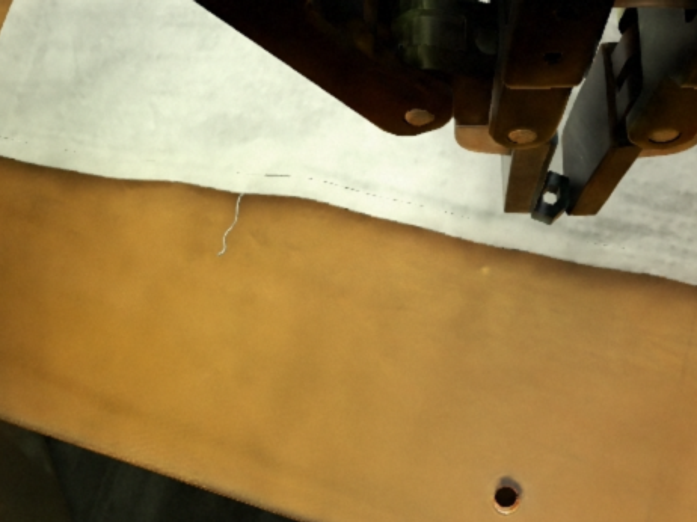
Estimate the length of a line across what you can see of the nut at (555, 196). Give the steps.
Actual size ≈ 1.2 cm
Edge pixels: (545, 223), (563, 175)
Size in pixels = √((563 − 545)² + (223 − 175)²) = 51 px
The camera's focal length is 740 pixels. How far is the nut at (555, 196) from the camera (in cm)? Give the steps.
Distance = focal length × actual size / size in pixels = 740 × 1.2 / 51 = 17.4 cm
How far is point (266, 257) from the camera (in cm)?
24.5
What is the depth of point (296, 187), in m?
0.244
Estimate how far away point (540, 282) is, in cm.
23.1
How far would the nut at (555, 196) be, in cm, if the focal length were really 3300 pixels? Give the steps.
Distance = focal length × actual size / size in pixels = 3300 × 1.2 / 51 = 77.6 cm
